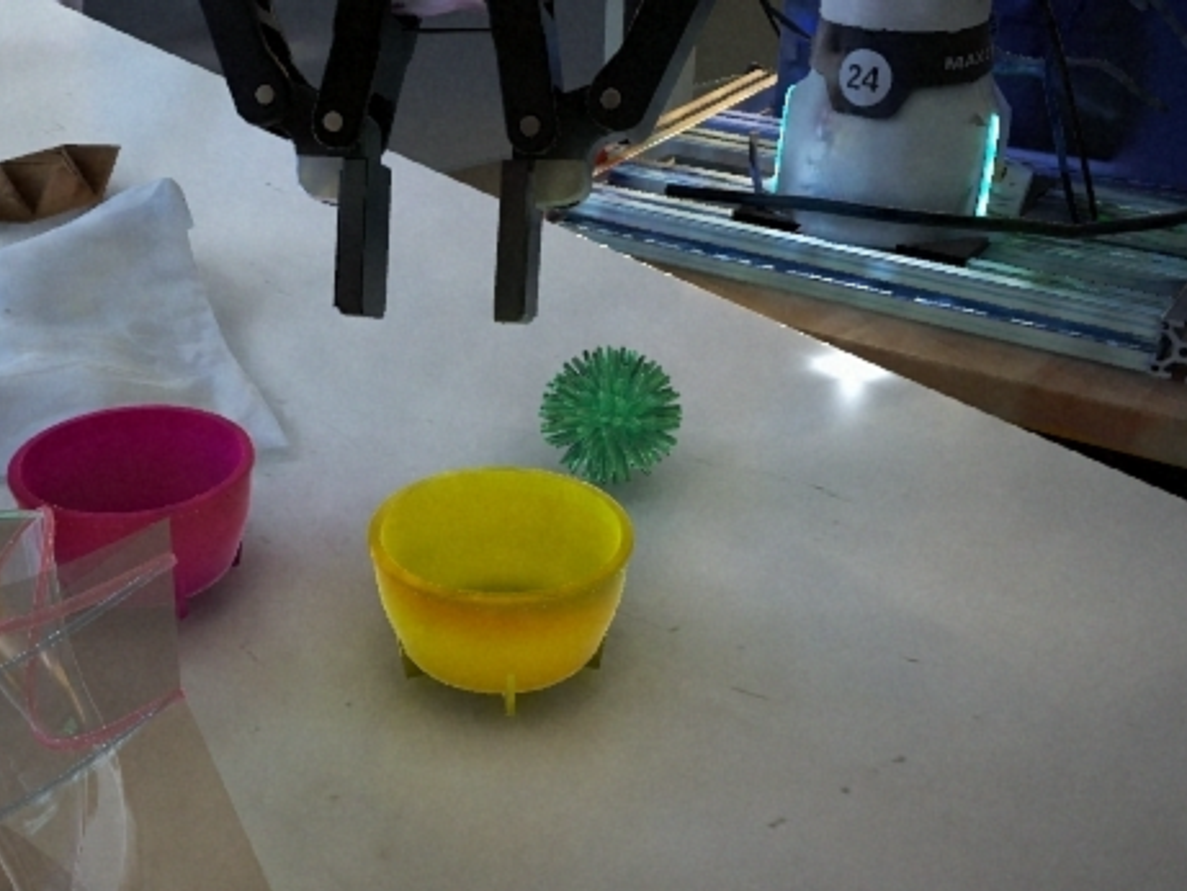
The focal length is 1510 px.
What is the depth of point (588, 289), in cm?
55.3
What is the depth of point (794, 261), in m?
1.051
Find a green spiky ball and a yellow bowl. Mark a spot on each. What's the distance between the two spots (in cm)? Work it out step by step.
Green spiky ball: pixel (603, 405), depth ≈ 40.9 cm
Yellow bowl: pixel (521, 554), depth ≈ 36.8 cm
Gap in the image plane ≈ 4.6 cm
Depth gap = 40.9 - 36.8 = 4.1 cm
Total distance = √(gap in the image plane² + depth gap²) = √(4.6² + 4.1²) = 6.2 cm
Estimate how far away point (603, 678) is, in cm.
34.7
